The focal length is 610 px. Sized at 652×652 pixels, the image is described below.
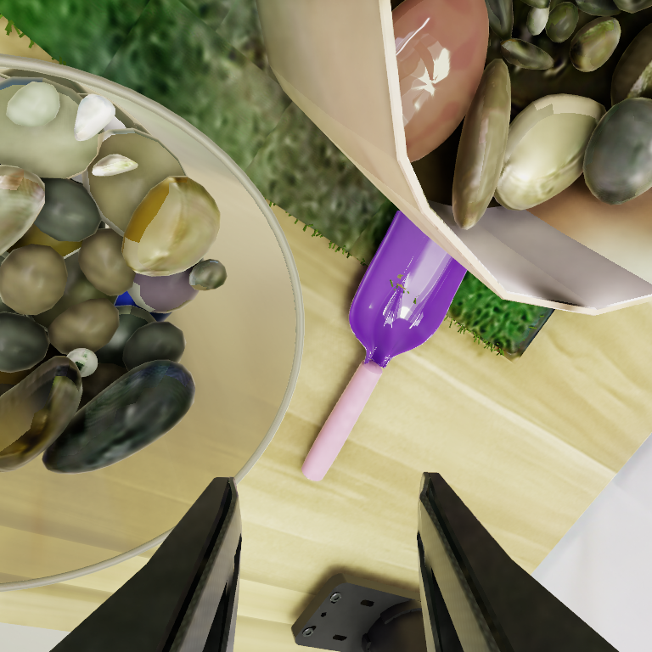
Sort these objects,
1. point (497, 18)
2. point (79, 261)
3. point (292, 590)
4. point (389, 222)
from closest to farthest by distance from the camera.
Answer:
1. point (497, 18)
2. point (79, 261)
3. point (389, 222)
4. point (292, 590)

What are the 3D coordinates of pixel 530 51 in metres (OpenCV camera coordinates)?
(0.082, -0.110, 0.242)

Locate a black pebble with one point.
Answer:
(120, 412)

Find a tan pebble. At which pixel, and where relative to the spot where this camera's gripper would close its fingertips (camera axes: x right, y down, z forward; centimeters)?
(161, 245), offset (-6.4, -6.9, 10.0)

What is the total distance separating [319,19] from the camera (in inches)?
7.33

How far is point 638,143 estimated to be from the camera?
9.52 inches

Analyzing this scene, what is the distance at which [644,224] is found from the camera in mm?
255

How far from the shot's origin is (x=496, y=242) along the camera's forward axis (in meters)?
0.258

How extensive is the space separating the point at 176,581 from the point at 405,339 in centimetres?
33.2

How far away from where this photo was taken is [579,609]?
2.071 feet

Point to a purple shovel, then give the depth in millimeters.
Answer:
(377, 303), 398 millimeters

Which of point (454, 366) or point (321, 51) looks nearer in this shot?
point (321, 51)

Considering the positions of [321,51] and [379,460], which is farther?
[379,460]

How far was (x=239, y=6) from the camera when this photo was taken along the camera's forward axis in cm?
28.9

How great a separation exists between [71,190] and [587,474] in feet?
1.808

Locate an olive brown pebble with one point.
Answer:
(480, 152)

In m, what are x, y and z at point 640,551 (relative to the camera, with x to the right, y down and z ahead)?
(0.319, 0.228, 0.613)

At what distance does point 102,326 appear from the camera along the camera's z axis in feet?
0.841

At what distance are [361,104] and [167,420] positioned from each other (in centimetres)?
14.4

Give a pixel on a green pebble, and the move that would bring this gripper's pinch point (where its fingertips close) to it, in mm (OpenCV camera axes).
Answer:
(201,274), offset (-53, -60, 121)

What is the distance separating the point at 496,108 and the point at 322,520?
0.356 m

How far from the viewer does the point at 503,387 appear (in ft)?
1.622
